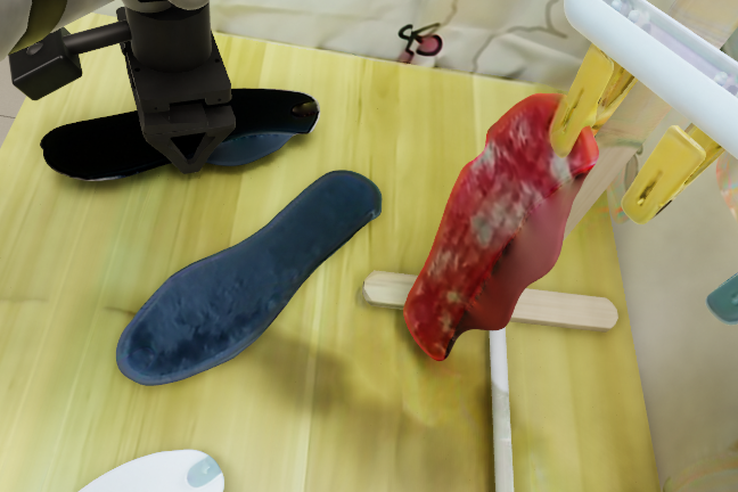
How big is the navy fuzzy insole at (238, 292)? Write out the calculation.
Physical size ≈ 25.5 cm
Opposite edges: (119, 371), (382, 198)
Size in pixels = √((382 - 119)² + (371 - 198)²) = 315 px
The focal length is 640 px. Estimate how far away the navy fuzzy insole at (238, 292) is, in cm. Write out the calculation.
Depth = focal length × physical size / size in pixels = 640 × 25.5 / 315 = 51.8 cm
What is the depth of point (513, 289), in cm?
36.6
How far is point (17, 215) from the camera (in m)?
0.512
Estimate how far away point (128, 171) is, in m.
0.519
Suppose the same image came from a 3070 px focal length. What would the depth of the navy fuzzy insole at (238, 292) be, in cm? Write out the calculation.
Depth = focal length × physical size / size in pixels = 3070 × 25.5 / 315 = 248.5 cm
